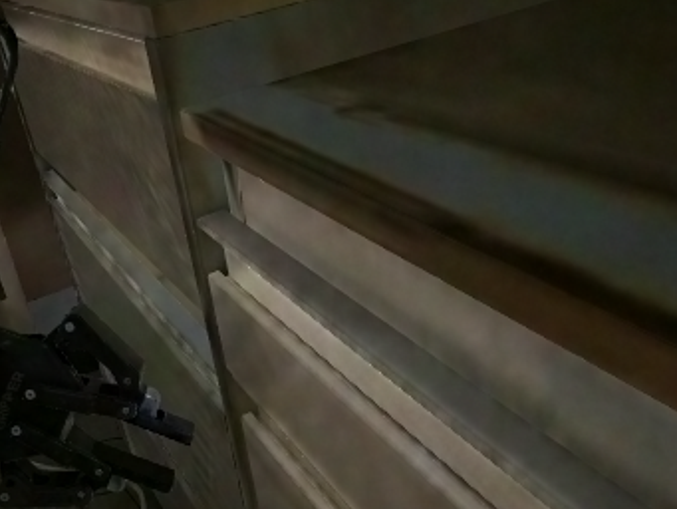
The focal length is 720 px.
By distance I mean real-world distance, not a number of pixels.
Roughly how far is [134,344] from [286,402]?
42.9cm

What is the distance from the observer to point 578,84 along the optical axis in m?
0.34

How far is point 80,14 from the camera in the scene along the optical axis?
20.02 inches

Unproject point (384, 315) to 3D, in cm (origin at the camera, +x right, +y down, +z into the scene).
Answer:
(1.9, 2.6, 31.8)

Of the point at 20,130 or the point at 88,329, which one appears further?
the point at 20,130

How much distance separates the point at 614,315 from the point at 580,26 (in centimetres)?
30.1

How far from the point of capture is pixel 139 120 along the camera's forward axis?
1.624 feet

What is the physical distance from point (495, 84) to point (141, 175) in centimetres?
28.4

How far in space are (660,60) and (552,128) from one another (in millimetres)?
96

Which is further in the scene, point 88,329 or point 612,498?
point 88,329

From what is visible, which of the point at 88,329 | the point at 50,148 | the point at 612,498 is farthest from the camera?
the point at 50,148

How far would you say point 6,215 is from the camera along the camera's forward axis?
44.14 inches

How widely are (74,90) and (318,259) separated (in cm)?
39.2

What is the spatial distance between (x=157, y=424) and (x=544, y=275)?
0.29 metres

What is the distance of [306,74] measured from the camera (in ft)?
1.40

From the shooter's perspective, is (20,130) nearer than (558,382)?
No

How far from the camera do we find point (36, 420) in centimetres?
41.1

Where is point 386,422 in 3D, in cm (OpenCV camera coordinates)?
(1.9, 7.1, 31.1)

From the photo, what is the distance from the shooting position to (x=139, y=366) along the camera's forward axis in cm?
42.5

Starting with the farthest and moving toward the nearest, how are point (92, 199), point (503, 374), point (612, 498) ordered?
point (92, 199), point (503, 374), point (612, 498)

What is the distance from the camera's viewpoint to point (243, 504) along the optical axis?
1.886ft

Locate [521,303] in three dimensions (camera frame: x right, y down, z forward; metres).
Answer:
(0.049, 0.014, 0.208)

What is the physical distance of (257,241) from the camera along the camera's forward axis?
391 mm
